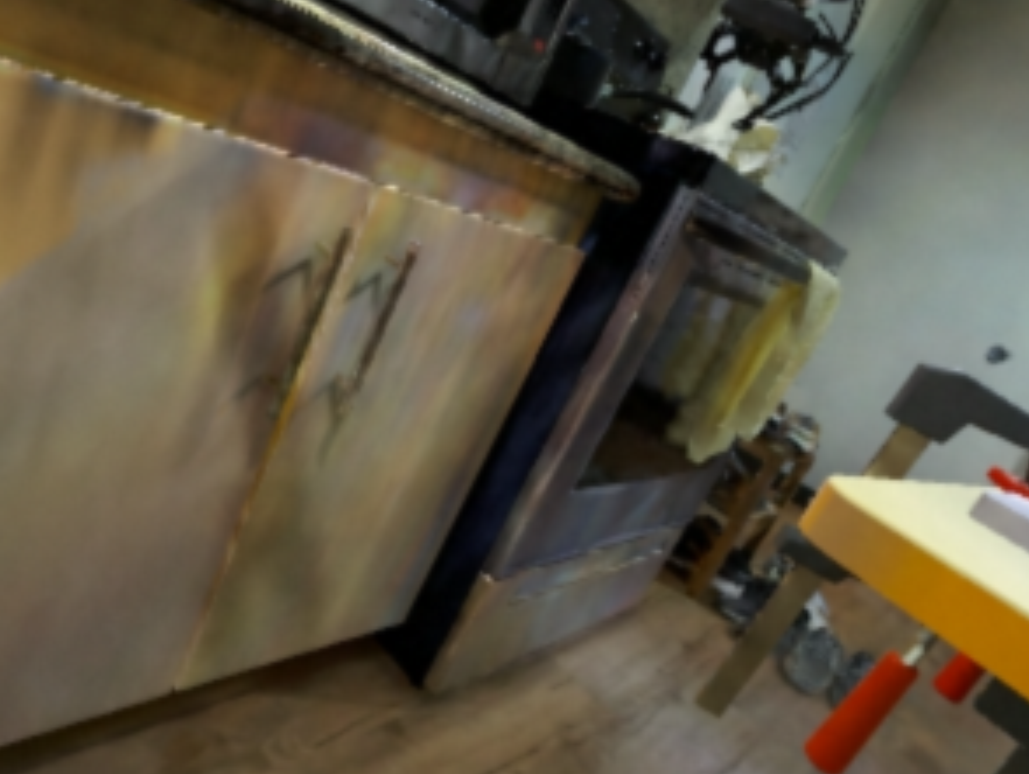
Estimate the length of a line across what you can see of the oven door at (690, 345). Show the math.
Real size ≈ 60.5 cm
Endpoints: (570, 556), (758, 227)
Apparent size = sqrt((758 - 570)^2 + (556 - 227)^2) = 379 px
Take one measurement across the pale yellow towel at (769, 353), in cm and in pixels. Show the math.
Real size ≈ 38.8 cm
Endpoints: (698, 462), (825, 271)
Apparent size = sqrt((825 - 698)^2 + (462 - 271)^2) = 229 px
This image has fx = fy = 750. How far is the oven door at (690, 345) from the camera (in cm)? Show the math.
Depth = focal length * real size / apparent size = 750 * 60.5 / 379 = 119.7 cm
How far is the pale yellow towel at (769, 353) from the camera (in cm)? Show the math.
Depth = focal length * real size / apparent size = 750 * 38.8 / 229 = 127.1 cm
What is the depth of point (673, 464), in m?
1.392
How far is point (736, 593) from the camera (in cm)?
192.7
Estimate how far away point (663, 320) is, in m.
1.053
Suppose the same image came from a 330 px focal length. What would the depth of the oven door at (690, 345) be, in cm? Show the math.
Depth = focal length * real size / apparent size = 330 * 60.5 / 379 = 52.7 cm
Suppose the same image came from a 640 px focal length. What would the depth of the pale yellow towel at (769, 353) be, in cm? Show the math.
Depth = focal length * real size / apparent size = 640 * 38.8 / 229 = 108.4 cm
